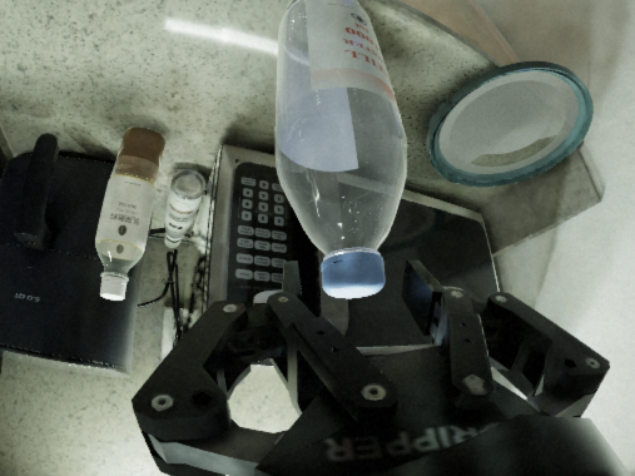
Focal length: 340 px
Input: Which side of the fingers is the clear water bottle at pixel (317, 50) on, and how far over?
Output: 1.2 centimetres to the left
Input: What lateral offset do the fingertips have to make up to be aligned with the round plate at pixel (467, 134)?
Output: 21.6 centimetres to the right
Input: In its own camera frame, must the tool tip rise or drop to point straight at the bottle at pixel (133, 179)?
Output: Up
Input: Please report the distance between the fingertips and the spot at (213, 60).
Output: 27.3 centimetres
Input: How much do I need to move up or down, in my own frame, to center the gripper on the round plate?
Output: 7.8 centimetres up
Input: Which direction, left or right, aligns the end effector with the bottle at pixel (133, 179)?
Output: Left
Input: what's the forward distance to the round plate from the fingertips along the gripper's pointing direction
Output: 27.9 centimetres
